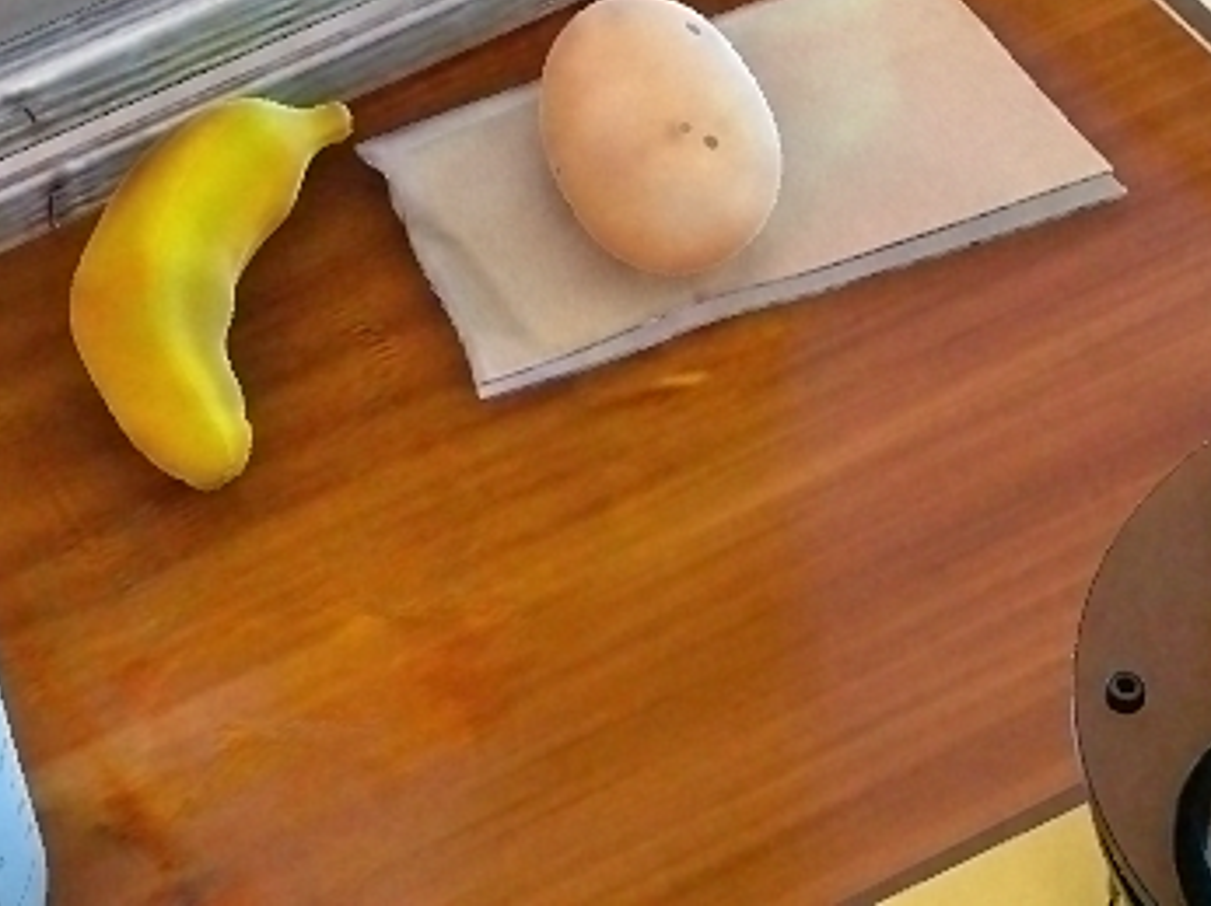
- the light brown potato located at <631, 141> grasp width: 40 millimetres
